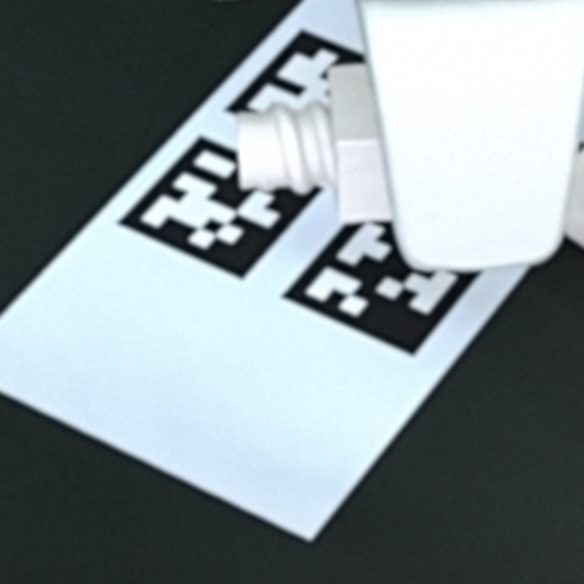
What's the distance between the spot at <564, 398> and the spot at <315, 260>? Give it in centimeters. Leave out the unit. 9.2
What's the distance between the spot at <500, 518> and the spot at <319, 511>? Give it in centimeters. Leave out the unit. 5.1
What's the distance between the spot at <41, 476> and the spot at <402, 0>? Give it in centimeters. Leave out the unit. 24.7
